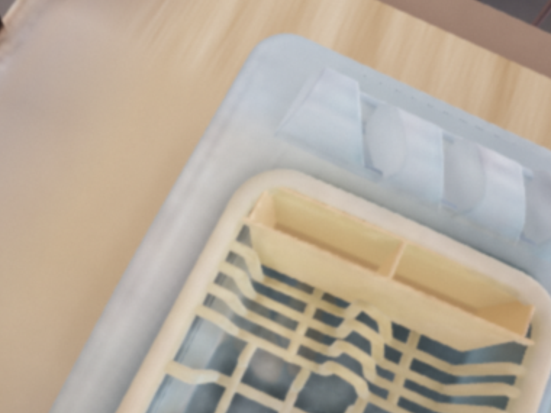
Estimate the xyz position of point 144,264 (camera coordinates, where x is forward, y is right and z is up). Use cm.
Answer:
(18.3, -4.7, -2.1)

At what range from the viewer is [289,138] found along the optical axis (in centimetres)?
19.6

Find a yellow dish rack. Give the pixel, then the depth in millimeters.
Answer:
(422,289), 215 millimeters

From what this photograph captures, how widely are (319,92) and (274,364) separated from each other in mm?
124

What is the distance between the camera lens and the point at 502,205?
0.563 ft

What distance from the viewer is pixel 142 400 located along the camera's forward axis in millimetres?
161

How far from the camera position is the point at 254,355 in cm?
22.5

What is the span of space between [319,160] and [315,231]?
0.033 m

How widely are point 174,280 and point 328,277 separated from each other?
6.0 centimetres

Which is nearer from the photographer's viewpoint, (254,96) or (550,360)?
(550,360)

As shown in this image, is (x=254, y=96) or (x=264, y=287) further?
(x=264, y=287)

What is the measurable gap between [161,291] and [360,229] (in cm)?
7.7

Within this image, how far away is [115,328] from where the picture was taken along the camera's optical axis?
177mm

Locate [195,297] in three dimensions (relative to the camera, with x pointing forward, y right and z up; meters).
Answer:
(0.170, -0.027, -0.032)

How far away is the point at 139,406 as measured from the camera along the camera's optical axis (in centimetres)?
16.0

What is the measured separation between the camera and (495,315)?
0.194 meters

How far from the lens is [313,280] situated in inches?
8.11
